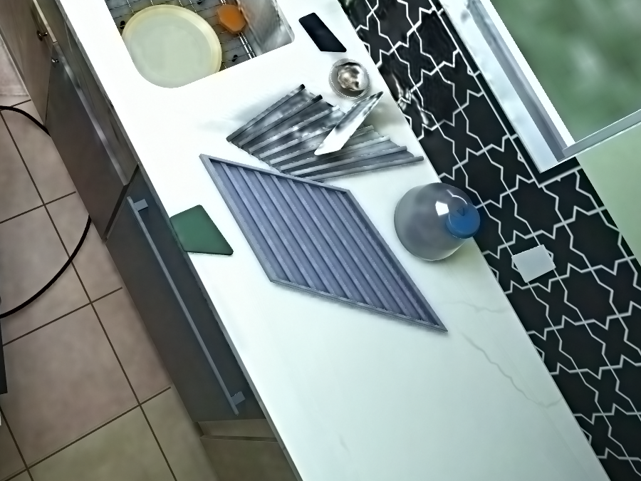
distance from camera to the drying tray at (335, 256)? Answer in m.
About 1.72 m from the camera.
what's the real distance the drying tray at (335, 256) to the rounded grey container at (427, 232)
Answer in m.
Somewhere around 0.22 m.
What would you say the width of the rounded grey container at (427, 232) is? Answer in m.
The rounded grey container at (427, 232): about 0.19 m.
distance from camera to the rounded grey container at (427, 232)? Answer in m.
Depth: 1.71 m.
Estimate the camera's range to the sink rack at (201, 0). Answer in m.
About 2.07 m.
